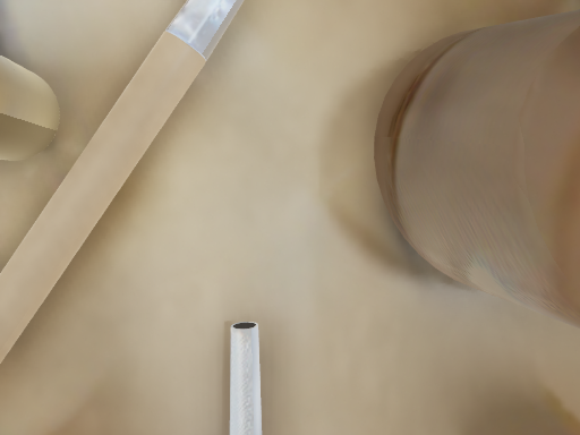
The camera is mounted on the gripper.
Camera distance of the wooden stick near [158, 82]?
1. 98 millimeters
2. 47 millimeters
1

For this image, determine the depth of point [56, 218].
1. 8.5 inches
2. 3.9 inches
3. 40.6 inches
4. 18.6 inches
2

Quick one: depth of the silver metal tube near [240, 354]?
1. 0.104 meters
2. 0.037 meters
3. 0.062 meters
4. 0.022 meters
1

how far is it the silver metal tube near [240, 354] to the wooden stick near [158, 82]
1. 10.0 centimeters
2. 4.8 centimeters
2

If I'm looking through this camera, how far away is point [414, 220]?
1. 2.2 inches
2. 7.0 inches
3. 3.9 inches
3

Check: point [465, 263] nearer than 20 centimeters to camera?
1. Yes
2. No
1

